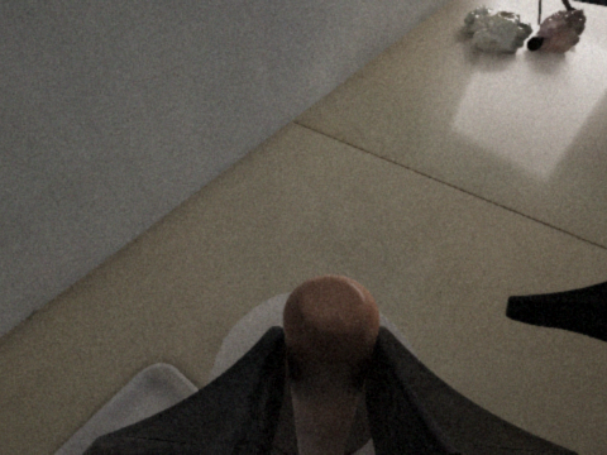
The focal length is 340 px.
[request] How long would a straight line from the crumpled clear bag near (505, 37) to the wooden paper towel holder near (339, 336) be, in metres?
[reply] 1.184
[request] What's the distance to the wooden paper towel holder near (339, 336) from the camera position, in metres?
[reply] 0.081
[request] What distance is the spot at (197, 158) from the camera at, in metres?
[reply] 0.609
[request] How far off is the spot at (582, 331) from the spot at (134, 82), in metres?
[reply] 0.538
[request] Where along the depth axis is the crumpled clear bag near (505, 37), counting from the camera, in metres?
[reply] 0.946
